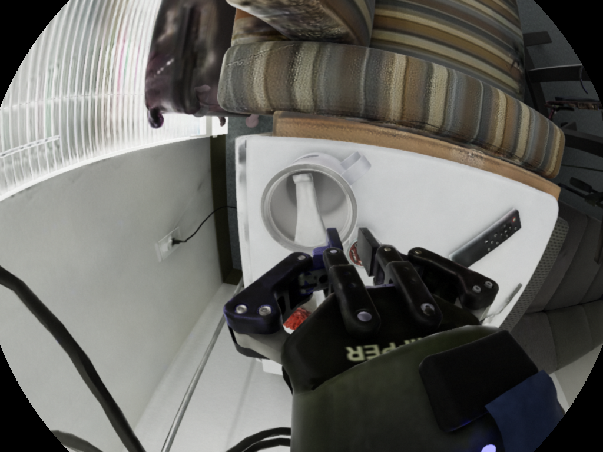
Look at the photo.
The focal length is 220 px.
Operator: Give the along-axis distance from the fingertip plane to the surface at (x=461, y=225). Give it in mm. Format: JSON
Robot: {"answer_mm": 111}
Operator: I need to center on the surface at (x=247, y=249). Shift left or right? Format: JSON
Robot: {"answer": "left"}
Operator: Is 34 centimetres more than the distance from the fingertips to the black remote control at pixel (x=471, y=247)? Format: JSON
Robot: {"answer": true}
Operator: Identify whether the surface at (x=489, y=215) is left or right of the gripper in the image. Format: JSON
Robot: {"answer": "right"}
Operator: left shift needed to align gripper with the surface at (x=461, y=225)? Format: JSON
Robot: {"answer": false}
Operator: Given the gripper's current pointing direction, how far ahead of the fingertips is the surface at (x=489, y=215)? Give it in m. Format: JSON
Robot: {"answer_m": 0.103}
